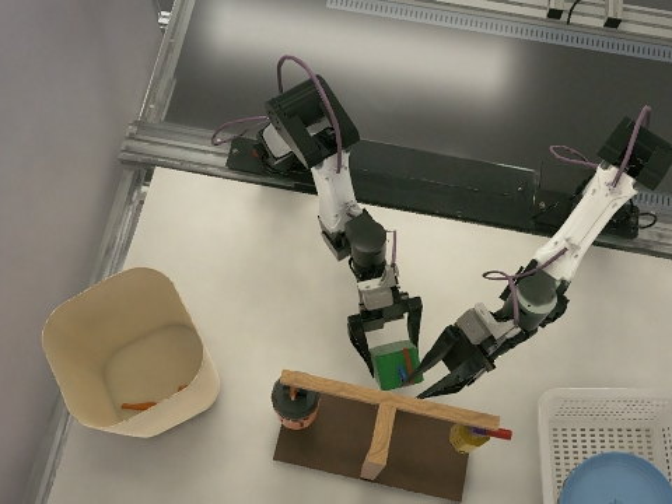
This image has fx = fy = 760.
Depth estimate for the cream trash bin @ (116, 349), please. -> 138cm.
So how far away from us is the surface at (67, 329) in this picture? -> 120cm.
The wooden hanging rack @ (401, 454) or the surface at (499, 343): which one is nearer the camera? -> The surface at (499, 343).
